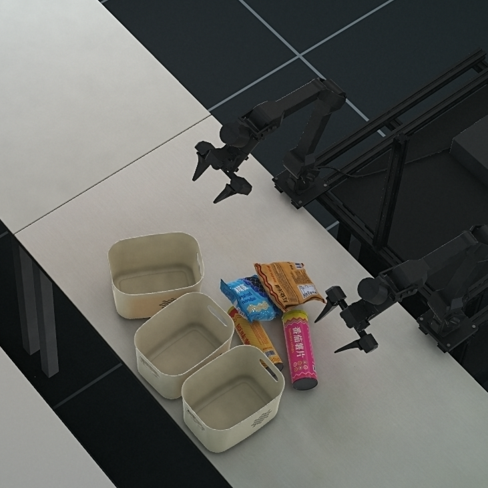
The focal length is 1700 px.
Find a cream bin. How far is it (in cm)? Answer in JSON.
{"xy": [250, 385], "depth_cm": 448.4}
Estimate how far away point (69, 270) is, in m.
4.69
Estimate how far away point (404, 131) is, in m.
4.94
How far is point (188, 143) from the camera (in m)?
4.94
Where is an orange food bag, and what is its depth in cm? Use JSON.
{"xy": [287, 286], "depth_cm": 453.8}
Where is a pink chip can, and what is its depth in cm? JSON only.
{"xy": [296, 322], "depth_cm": 451.7}
